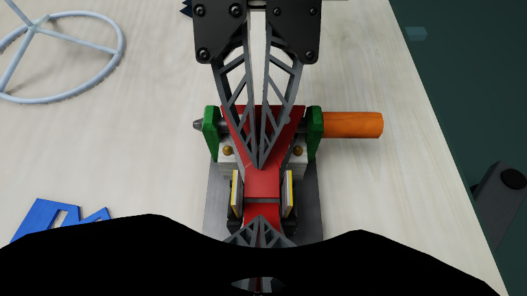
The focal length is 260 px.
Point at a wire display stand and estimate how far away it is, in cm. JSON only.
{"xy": [35, 26], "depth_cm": 24.4}
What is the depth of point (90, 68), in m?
0.274
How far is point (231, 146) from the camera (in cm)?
17.5
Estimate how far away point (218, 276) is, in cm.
1.6
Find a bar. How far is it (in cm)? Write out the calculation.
Pixel: (346, 120)
Edge pixels: (323, 125), (383, 125)
Size in pixels = 383 - 323 = 60 px
True size ~ 3.9 cm
Depth = focal length * true size / size in pixels = 260 * 3.9 / 60 = 16.9 cm
